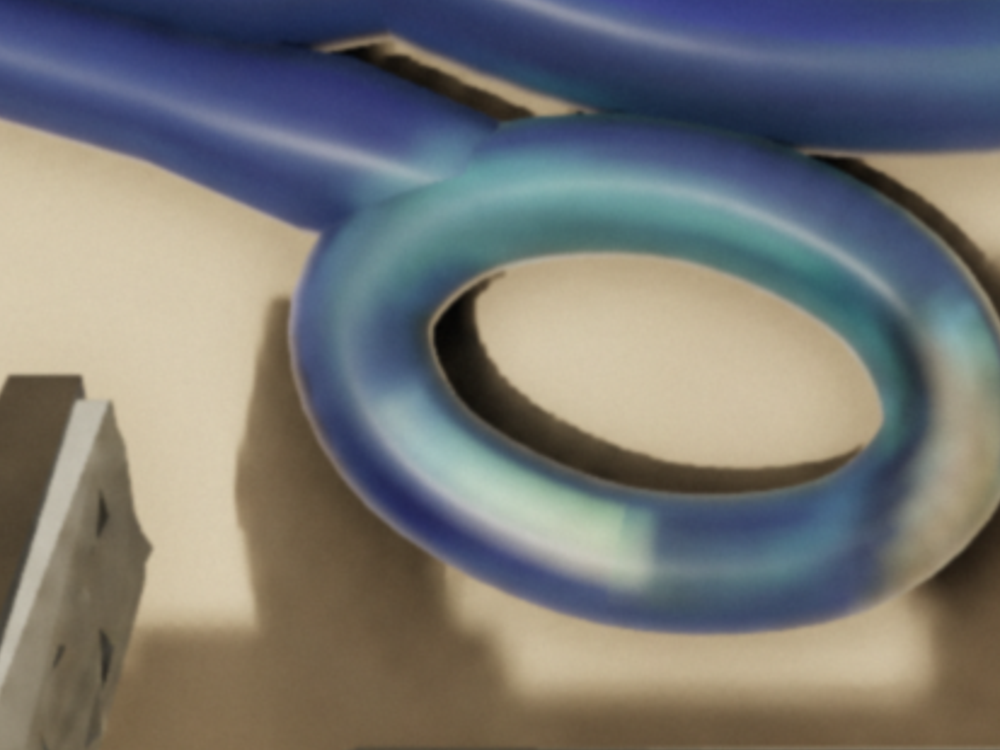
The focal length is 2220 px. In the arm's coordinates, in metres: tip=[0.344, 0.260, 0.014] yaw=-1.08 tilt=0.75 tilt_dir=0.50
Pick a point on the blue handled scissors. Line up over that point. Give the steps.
Blue handled scissors: at (248, 110)
Going straight down, the gripper lands at: (684, 496)
Gap right in the picture ≈ -0.031 m
Gap up in the picture ≈ 0.028 m
Picture right, in the arm's axes = (cos(yaw), sin(yaw)) = (cos(-1.08), sin(-1.08)) = (0.471, -0.882)
Picture up, in the arm's axes = (-sin(yaw), cos(yaw)) = (0.882, 0.471)
Move = gap right * picture right + gap up * picture up = -0.031 * (0.471, -0.882) + 0.028 * (0.882, 0.471) = (0.010, 0.041) m
New position = tip + move = (0.344, 0.260) + (0.010, 0.041) = (0.354, 0.301) m
Distance to move = sqrt(0.010^2 + 0.041^2) = 0.042 m
Already lined up (within 0.02 m)? 0.042 >= 0.02, so no
